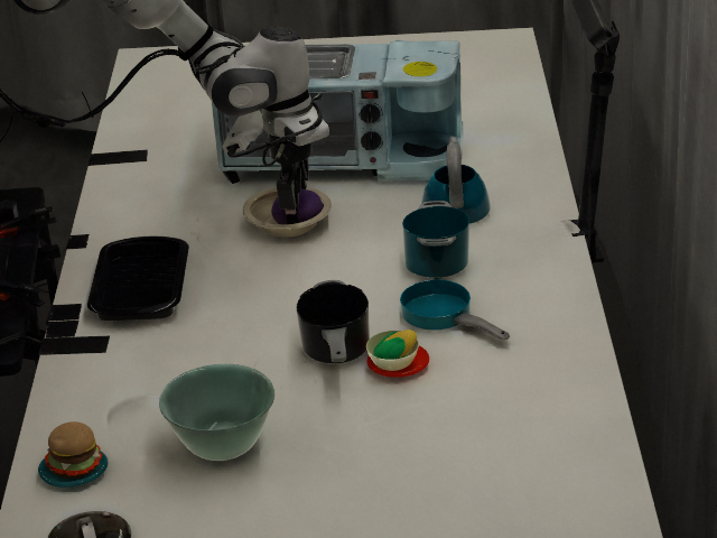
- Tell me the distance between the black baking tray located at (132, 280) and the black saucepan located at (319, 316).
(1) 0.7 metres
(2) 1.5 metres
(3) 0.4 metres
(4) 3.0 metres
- 3
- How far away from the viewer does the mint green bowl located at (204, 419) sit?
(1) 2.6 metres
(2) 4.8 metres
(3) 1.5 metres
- 1
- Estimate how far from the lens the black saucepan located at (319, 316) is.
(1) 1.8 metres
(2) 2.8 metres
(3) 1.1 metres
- 2
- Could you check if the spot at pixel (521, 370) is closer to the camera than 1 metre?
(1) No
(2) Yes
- 1
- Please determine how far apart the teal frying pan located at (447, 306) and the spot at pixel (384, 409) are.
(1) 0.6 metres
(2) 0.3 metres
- 2
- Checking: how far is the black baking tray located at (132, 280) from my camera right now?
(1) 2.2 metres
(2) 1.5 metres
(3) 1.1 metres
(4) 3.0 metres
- 4
